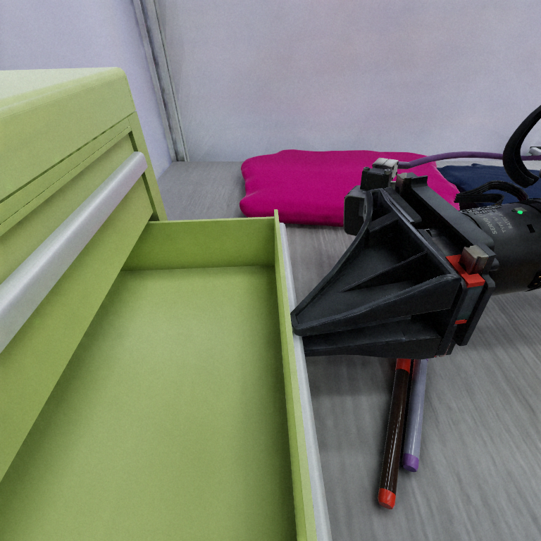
How far is the spot at pixel (x=452, y=449) from where the picture was taken (cm)? Number only.
Answer:
17.4
Depth estimate for the dark brown pen at (x=395, y=420), please. Report lengths in cm. Number only.
Answer:
17.8
Checking: how far is the pale purple pen at (x=415, y=397) from my camera right now (cm)? Number only.
Answer:
18.9
Q: distance between the dark brown pen at (x=395, y=420) and the pale purple pen at (x=415, y=397) (cm)? Number only.
Answer:
2.3
Which one's nearer, the spot at pixel (x=445, y=494) or the spot at pixel (x=208, y=500)?
Answer:
spot at pixel (x=208, y=500)
What's farther from the viewpoint: the spot at pixel (x=38, y=320) or the spot at pixel (x=201, y=234)?
Answer:
spot at pixel (x=201, y=234)
Please report the distance between the lens and the spot at pixel (x=189, y=507). Report lengths in cm. Number only.
Answer:
12.7
Please report the distance between the lens and the spot at pixel (x=6, y=82). Report lengths in cm. Number only.
Answer:
13.1
